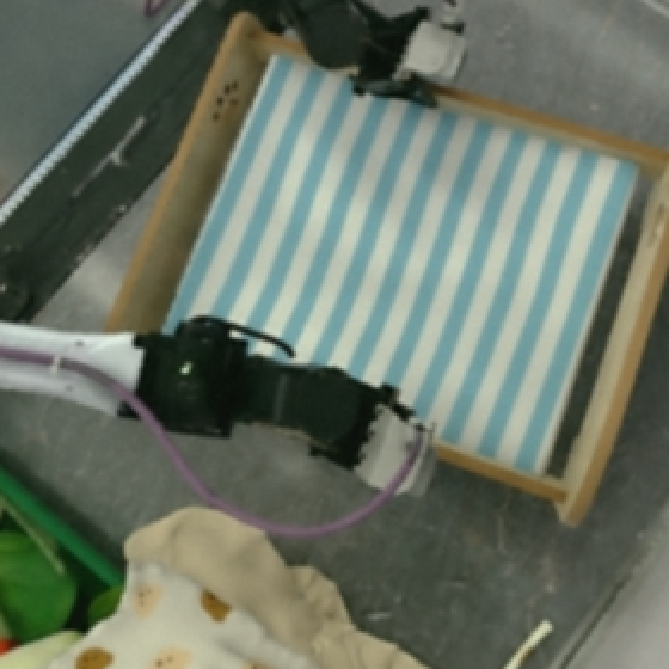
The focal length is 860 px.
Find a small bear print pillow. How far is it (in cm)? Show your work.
Pixel: (328, 593)
Opposite edges: (288, 566), (348, 616)
Size in pixels = √((348 - 288)² + (616 - 566)²) = 78 px
True size ≈ 8.3 cm
Distance = focal length · true size / size in pixels = 860 · 8.3 / 78 = 91.5 cm
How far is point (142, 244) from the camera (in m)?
0.875
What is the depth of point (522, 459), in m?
0.841
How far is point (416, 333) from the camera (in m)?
0.893
